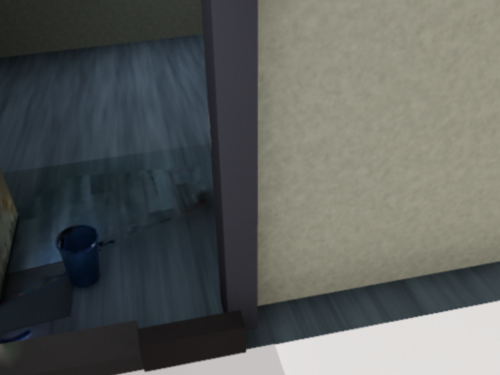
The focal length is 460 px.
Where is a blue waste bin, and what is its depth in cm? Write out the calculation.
Position in the image: (78, 252)
Edges: (76, 225), (79, 287)
Span in the image = √((79 − 76)² + (287 − 225)²) = 62 px
Real span ≈ 24.1 cm
Distance = focal length × real span ÷ span in the image = 460 × 24.1 ÷ 62 = 178.8 cm
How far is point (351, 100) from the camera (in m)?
1.262
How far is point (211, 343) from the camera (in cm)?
146.9
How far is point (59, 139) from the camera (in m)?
2.788
